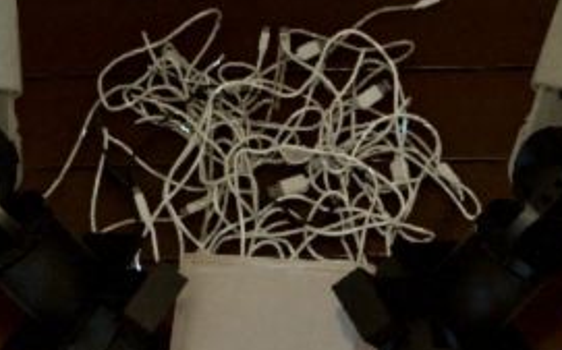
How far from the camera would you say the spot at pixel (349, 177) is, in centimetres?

154 cm.

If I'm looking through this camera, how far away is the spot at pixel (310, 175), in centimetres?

152 cm.

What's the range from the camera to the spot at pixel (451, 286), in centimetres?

122 cm.

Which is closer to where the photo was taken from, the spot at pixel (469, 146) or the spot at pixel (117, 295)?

The spot at pixel (117, 295).

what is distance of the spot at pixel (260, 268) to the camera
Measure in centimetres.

131 cm.

